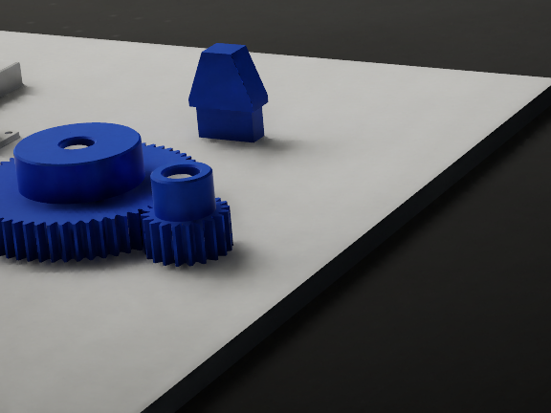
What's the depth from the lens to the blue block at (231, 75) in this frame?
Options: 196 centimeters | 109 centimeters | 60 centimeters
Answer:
60 centimeters
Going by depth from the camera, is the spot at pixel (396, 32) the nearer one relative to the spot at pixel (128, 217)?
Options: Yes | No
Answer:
No
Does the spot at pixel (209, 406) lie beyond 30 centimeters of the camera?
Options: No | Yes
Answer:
Yes
